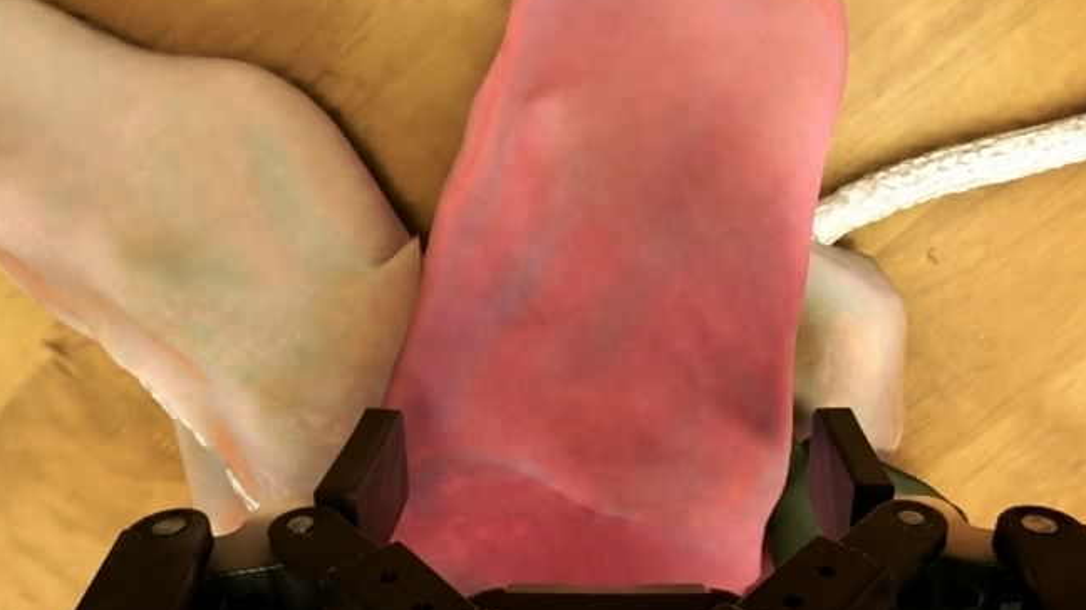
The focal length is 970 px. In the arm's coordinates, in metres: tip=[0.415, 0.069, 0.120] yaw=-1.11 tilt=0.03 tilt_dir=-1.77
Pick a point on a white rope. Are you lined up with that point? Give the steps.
White rope: pixel (917, 185)
Spot straight below the gripper: (605, 345)
Error right in the picture ≈ 0.089 m
Error up in the picture ≈ 0.033 m
Picture right, in the arm's axes = (cos(yaw), sin(yaw)) = (cos(-1.11), sin(-1.11)) = (0.445, -0.896)
Picture up, in the arm's axes = (-sin(yaw), cos(yaw)) = (0.896, 0.445)
Move = error right · picture right + error up · picture up = 0.089 · (0.445, -0.896) + 0.033 · (0.896, 0.445) = (0.069, -0.065) m
New position = tip + move = (0.415, 0.069) + (0.069, -0.065) = (0.484, 0.004) m
Length of the move = √(0.069² + (-0.065)²) = 0.095 m
Lined up (within 0.02 m)? 0.095 ≥ 0.02, so no
